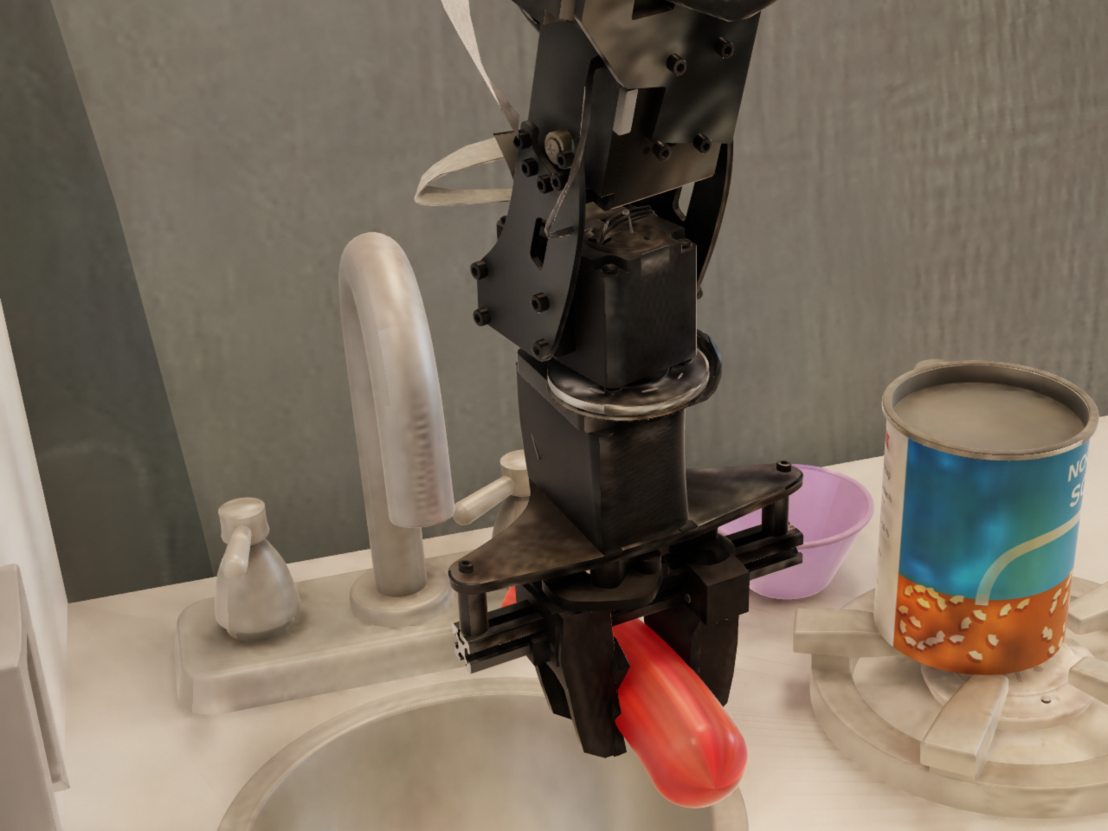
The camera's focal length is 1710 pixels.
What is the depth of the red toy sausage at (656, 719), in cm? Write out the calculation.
Physical size ≈ 2.5 cm
Endpoints: (625, 739), (707, 687)
Size in the image = √((707 − 625)² + (739 − 687)²) = 97 px
Distance from the camera = focal length × physical size / size in the image = 1710 × 2.5 / 97 = 44.1 cm
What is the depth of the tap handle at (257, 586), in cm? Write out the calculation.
Physical size ≈ 5.0 cm
Endpoints: (257, 498), (257, 641)
Size in the image = 641 − 498 = 143 px
Distance from the camera = focal length × physical size / size in the image = 1710 × 5.0 / 143 = 59.8 cm
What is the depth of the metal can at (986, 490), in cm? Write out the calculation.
Physical size ≈ 10.1 cm
Endpoints: (979, 675), (992, 361)
Size in the image = √((992 − 979)² + (675 − 361)²) = 314 px
Distance from the camera = focal length × physical size / size in the image = 1710 × 10.1 / 314 = 55.0 cm
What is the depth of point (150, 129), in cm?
63.9
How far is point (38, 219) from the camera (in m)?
0.644
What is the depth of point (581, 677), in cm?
43.7
